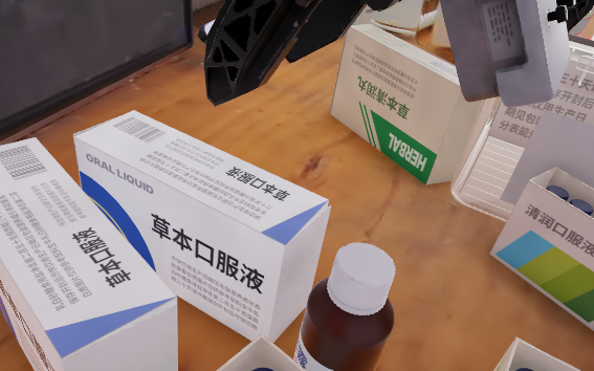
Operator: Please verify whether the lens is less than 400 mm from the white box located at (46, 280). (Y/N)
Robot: Y
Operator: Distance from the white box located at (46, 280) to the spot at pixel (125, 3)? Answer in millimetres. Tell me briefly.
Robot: roughly 395 mm
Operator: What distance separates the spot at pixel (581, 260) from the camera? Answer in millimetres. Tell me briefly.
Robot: Maybe 324 mm.
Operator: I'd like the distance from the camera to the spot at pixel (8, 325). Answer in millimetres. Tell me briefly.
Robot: That's 269 mm.
